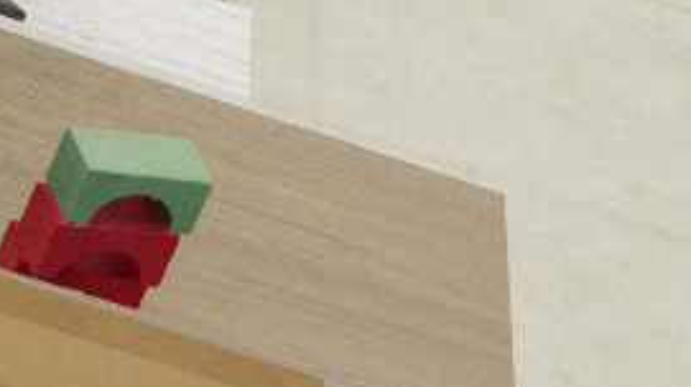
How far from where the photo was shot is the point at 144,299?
257.5 centimetres

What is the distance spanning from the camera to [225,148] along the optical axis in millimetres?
2702

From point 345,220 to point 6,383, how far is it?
0.577 m

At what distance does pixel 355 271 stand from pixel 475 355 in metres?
0.069

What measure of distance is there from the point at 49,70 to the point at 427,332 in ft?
0.720

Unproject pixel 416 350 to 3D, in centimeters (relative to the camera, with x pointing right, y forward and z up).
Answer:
(3.2, 262.5, -7.0)

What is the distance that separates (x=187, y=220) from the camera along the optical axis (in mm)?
2509

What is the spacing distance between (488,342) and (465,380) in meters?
0.038

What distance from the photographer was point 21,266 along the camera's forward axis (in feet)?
8.234

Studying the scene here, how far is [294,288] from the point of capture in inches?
103.46

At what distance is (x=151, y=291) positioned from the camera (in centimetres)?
258.2

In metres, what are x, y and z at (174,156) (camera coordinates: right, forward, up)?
(-0.073, 2.506, 0.016)

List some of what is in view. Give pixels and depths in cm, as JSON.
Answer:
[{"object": "red arch block", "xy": [146, 225], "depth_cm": 250.9}, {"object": "green arch block", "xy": [138, 159], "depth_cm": 249.3}]

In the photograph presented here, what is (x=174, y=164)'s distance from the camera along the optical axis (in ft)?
8.205

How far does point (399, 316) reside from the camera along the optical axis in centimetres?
264.2
